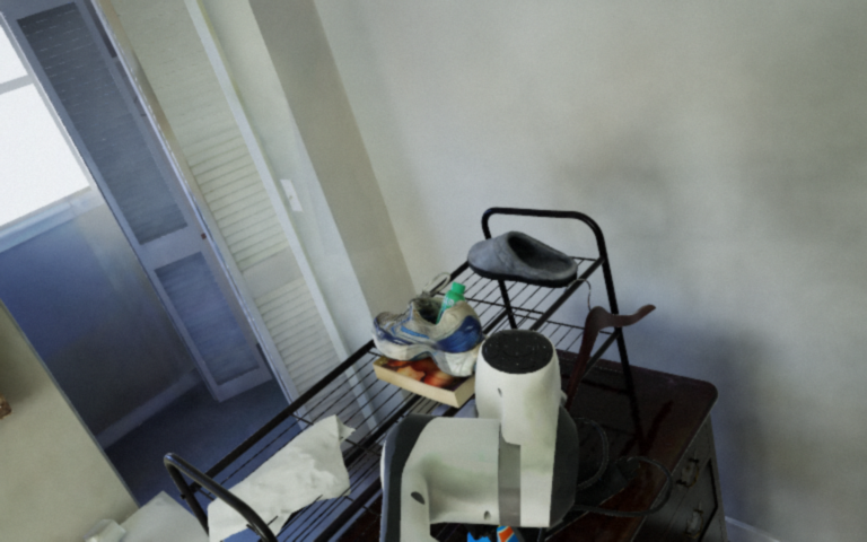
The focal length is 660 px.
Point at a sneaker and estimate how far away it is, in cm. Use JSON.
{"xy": [458, 341], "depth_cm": 100.0}
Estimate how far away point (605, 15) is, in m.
1.347
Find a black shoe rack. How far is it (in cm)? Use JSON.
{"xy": [259, 525], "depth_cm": 79.2}
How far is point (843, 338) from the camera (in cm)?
136.1
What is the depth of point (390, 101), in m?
1.926
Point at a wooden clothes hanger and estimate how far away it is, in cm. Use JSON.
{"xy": [600, 322], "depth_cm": 125.3}
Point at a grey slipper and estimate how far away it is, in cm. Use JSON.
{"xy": [507, 247], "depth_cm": 126.9}
